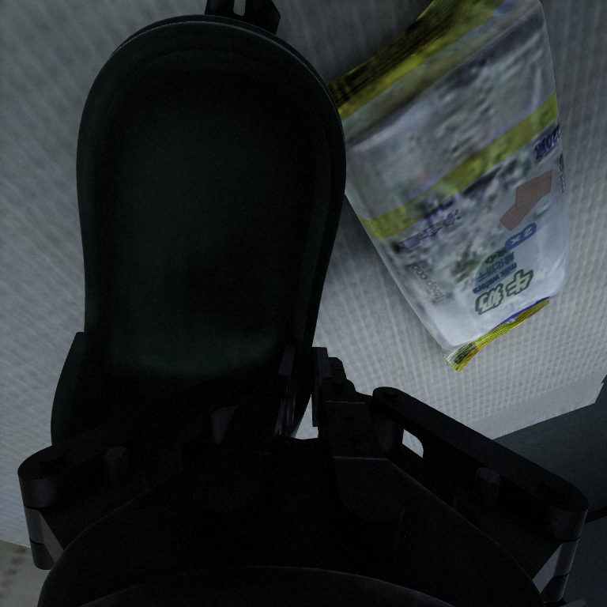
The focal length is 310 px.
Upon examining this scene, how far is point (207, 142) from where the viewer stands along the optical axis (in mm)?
104

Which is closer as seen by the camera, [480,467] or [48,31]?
[480,467]

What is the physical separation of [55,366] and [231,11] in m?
0.232

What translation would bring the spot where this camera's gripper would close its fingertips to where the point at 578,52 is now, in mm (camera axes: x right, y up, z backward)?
(145, 166, -12)

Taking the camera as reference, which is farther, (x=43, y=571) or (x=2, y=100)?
(x=43, y=571)

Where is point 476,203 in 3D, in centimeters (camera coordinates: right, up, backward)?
(8.4, 4.9, -15.2)

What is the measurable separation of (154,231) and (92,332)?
49 mm

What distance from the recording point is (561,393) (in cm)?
38.3

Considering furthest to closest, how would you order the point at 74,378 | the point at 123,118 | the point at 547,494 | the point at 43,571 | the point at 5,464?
the point at 43,571, the point at 5,464, the point at 74,378, the point at 123,118, the point at 547,494

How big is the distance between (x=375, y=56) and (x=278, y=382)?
0.137 meters

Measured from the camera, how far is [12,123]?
5.40 inches

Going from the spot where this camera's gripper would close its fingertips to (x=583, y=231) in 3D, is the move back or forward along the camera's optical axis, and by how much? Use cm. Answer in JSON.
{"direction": "forward", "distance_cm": 8.5}

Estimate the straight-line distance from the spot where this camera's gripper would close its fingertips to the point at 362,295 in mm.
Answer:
97

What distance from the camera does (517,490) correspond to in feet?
0.232

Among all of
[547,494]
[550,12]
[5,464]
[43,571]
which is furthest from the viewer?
[43,571]

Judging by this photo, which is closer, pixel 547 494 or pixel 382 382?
pixel 547 494

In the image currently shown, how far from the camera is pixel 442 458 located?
86mm

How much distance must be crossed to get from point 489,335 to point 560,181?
0.129 meters

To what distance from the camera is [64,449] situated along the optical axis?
7.3cm

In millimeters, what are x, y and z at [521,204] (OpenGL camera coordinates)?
(109, 50, -157)

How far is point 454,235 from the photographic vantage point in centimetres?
16.1

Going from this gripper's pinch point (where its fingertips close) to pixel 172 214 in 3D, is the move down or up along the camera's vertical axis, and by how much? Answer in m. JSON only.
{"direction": "up", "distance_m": 0.066}

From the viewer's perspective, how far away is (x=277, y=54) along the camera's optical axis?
0.083m

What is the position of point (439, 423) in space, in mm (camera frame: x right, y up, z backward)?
(41, -36, -93)

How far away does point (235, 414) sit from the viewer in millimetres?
84

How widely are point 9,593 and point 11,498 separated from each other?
0.153 metres
